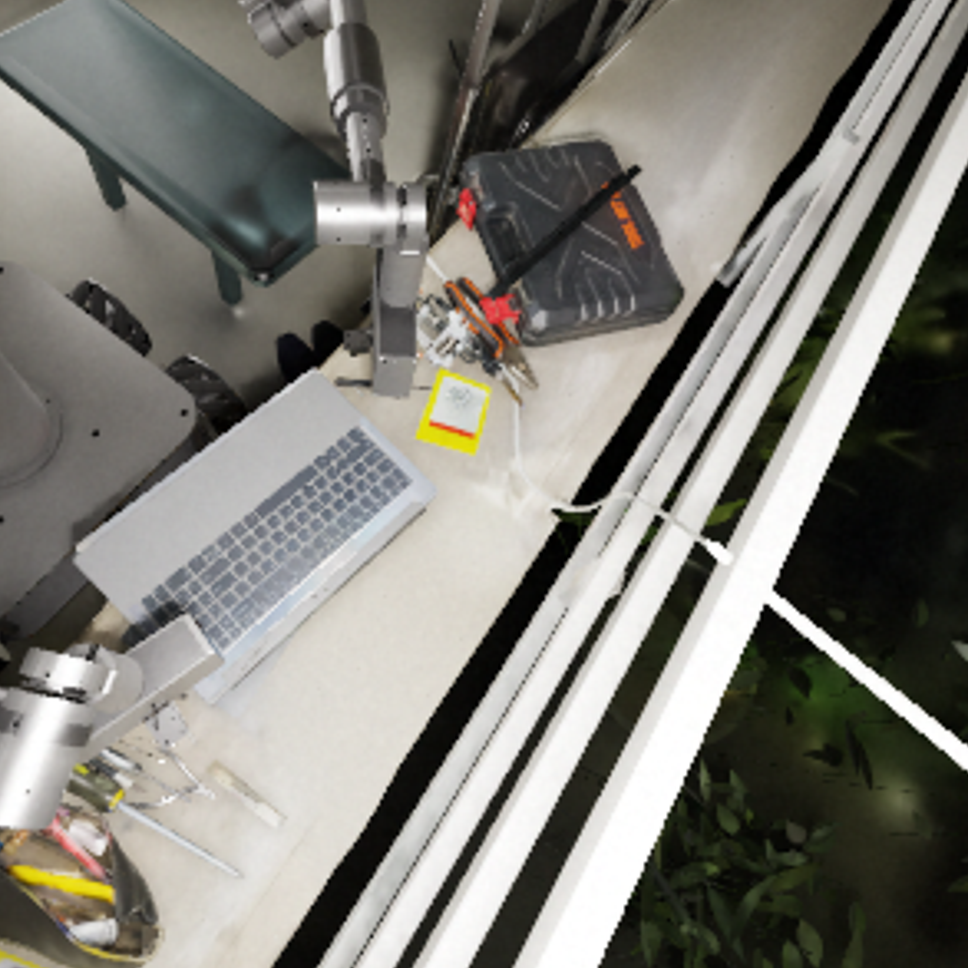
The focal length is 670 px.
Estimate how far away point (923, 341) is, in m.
1.876
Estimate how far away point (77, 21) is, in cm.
137.0
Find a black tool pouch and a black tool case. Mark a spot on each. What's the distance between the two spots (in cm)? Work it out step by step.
Black tool pouch: pixel (1, 900), depth ≈ 61.5 cm
Black tool case: pixel (593, 279), depth ≈ 92.8 cm
Difference in the image plane ≈ 91.0 cm
Depth difference = 92.8 - 61.5 = 31.3 cm
Total distance = √(difference in the image plane² + depth difference²) = √(91.0² + 31.3²) = 96.2 cm
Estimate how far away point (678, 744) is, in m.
0.277
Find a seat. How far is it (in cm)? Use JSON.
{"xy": [61, 71], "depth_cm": 131.5}
